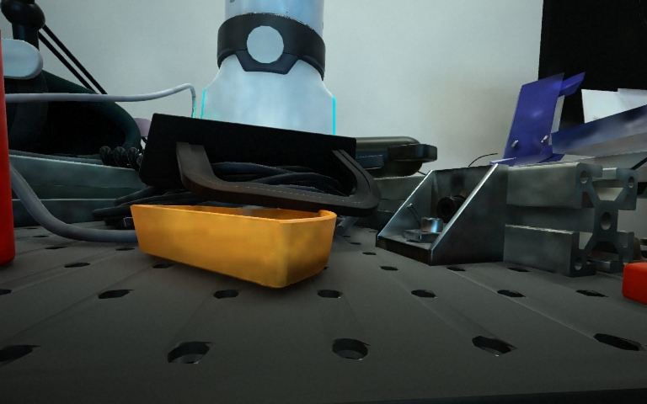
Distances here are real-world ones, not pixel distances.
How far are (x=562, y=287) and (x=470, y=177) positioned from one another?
57 millimetres

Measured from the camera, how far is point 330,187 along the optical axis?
18.6cm

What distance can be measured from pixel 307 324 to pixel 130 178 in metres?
0.226

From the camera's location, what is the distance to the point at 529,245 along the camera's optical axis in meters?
0.109

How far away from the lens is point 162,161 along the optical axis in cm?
13.0

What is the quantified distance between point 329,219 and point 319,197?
4.4 cm

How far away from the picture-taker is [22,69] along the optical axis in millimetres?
177

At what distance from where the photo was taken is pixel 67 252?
102mm

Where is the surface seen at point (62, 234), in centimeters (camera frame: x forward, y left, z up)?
(11.7, 10.9, -1.4)

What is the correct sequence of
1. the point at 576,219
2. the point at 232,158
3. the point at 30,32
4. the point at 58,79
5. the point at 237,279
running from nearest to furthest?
the point at 237,279, the point at 576,219, the point at 232,158, the point at 58,79, the point at 30,32

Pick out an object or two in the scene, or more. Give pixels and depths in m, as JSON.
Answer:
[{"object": "small orange container", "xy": [222, 231], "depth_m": 0.075}]

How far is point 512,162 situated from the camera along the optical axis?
23.43 inches

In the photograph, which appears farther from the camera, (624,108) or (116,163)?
(624,108)

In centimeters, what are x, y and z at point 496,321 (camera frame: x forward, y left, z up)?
(5.8, -3.6, -2.5)

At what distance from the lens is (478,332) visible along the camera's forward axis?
5.4 cm

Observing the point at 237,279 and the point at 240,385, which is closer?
the point at 240,385

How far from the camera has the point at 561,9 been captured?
0.719 m

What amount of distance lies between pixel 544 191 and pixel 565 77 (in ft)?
2.930
